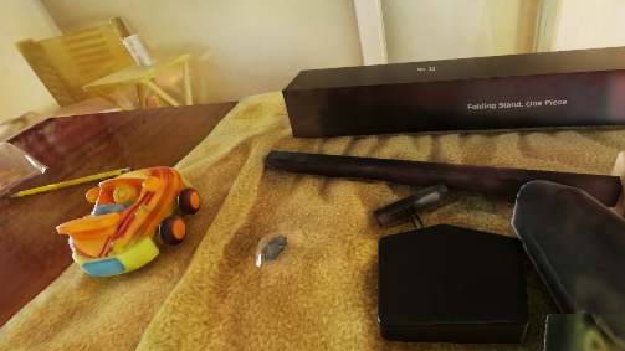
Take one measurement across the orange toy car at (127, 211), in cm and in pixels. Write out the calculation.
Real size ≈ 9.0 cm
Edges: (108, 179), (154, 257)
Size in pixels = √((154 - 108)² + (257 - 179)²) = 91 px
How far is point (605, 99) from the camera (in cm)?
35.8
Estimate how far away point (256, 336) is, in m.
0.230
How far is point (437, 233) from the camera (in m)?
0.250
